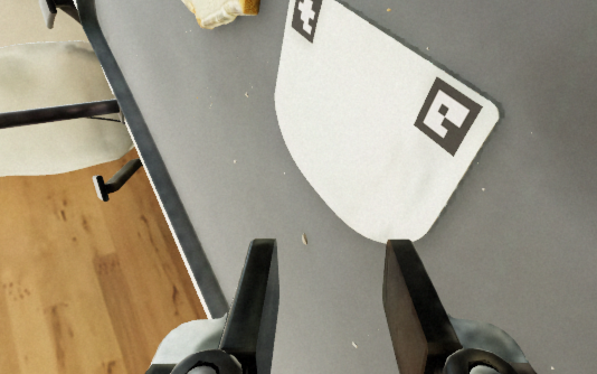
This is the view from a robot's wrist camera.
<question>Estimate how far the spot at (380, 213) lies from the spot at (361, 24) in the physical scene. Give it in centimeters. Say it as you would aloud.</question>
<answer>eight centimetres</answer>
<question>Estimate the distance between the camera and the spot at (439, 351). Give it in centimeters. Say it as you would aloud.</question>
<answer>six centimetres</answer>
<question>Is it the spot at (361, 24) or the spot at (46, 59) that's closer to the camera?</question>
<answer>the spot at (361, 24)</answer>
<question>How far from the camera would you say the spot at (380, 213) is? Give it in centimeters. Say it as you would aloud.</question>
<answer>sixteen centimetres</answer>
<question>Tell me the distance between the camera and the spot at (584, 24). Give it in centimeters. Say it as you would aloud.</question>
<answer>nine centimetres</answer>
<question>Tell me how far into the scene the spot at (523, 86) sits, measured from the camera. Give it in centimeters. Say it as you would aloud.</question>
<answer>ten centimetres</answer>
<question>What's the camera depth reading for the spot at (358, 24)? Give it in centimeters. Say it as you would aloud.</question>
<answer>fifteen centimetres</answer>
